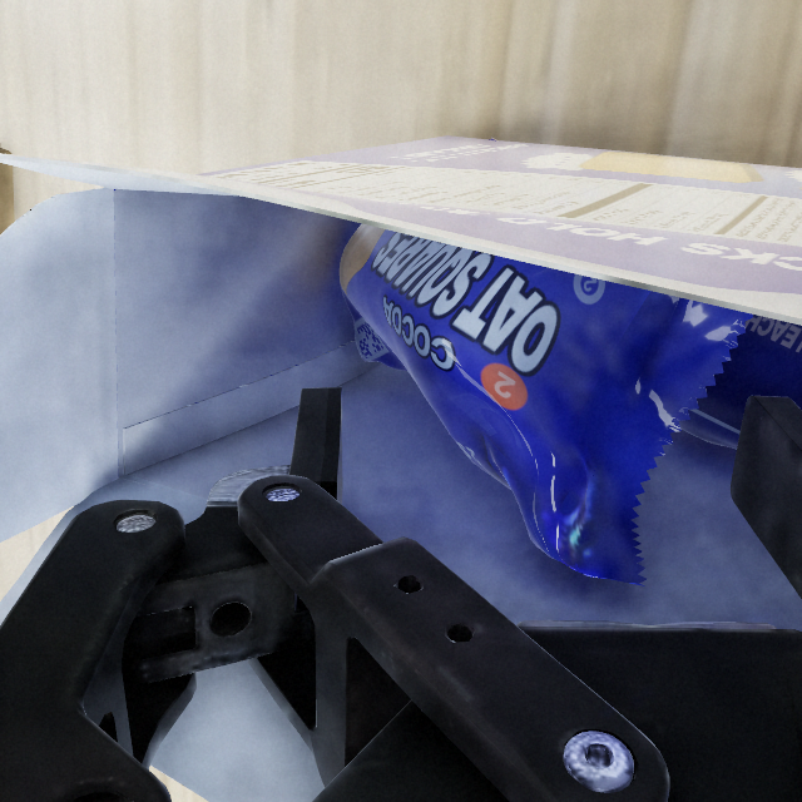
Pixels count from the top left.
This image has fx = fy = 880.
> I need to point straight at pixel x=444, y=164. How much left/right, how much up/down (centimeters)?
1.7 cm left and 4.5 cm up.
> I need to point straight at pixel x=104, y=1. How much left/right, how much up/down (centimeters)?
12.6 cm left and 7.7 cm up.
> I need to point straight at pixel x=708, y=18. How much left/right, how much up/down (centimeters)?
5.1 cm right and 7.2 cm up.
